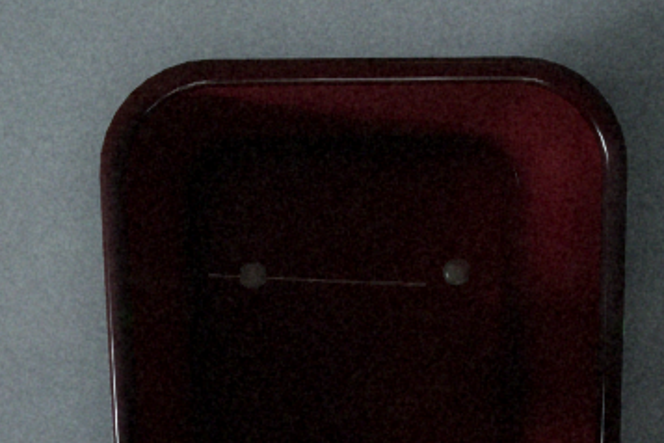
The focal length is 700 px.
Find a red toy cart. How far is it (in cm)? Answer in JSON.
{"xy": [400, 362], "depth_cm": 8.6}
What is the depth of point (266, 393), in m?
0.085
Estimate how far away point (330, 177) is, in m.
0.083
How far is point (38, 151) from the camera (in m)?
0.104
